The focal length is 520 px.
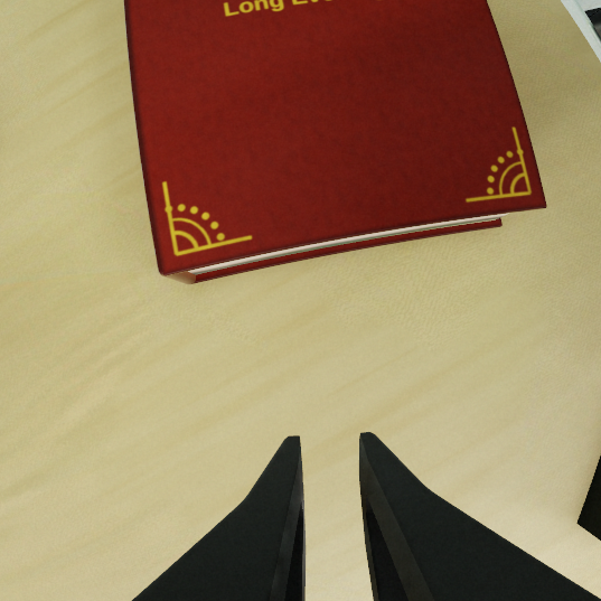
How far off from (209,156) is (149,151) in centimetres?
2.6

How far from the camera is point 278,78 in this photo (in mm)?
211

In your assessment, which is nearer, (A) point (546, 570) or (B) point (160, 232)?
(A) point (546, 570)

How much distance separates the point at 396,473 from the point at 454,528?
22mm

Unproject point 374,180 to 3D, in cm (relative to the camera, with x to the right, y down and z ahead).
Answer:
(3.0, -5.0, 21.0)

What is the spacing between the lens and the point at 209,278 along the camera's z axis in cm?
26.0

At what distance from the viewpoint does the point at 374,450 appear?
0.097 metres

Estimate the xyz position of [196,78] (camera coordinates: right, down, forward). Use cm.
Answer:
(-4.6, -9.8, 21.0)

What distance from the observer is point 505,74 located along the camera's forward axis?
8.40 inches

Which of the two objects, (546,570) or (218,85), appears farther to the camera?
(218,85)

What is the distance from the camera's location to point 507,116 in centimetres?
21.2

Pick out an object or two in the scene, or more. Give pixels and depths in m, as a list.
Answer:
- thick red book (368,38): 0.213 m

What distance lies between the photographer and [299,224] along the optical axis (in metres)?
0.209

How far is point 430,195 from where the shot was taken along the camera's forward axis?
8.27 inches

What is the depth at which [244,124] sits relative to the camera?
0.689 ft

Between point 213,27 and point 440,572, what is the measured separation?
0.754ft

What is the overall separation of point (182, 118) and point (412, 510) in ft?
0.623
